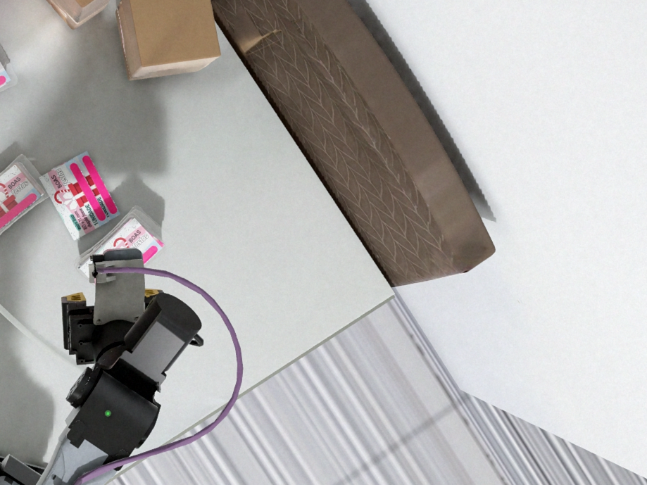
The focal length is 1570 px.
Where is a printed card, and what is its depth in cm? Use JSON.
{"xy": [70, 189], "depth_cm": 194.7}
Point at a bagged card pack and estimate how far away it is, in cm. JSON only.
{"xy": [15, 179], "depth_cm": 190.0}
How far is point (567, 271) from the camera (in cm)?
175.9
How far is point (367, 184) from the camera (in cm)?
192.8
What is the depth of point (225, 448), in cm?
278.3
